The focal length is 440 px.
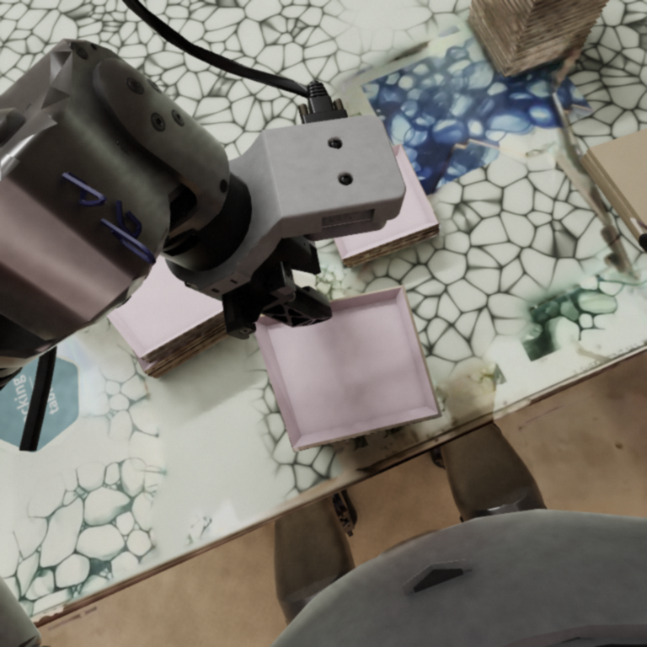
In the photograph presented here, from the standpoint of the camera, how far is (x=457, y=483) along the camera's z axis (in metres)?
0.530

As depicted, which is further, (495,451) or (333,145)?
(495,451)

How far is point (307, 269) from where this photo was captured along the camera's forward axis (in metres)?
0.304

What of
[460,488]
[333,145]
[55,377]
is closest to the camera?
[333,145]

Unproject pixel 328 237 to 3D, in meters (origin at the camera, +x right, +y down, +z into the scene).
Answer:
(0.002, -0.040, 0.208)

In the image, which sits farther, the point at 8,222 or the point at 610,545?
the point at 610,545

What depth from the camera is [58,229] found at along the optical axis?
10.6 cm

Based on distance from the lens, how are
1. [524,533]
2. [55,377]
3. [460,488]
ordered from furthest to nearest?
[460,488], [55,377], [524,533]

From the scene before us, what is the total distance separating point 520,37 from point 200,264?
0.476 m

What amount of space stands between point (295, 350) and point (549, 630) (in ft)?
0.746

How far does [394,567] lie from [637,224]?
449 mm

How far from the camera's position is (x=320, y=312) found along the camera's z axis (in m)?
0.269

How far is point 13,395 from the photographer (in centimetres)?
48.4

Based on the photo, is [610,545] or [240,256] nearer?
[610,545]

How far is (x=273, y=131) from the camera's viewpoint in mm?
197

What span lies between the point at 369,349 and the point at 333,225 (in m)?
0.143

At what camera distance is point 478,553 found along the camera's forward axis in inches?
6.59

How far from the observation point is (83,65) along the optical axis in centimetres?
13.5

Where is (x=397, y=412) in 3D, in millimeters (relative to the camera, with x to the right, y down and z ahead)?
(52, 63, 313)

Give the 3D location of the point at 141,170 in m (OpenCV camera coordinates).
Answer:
(-0.057, -0.048, 0.137)

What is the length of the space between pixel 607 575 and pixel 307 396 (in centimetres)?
20.7

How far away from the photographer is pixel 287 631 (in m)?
0.183

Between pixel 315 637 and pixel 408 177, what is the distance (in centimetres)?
42.4
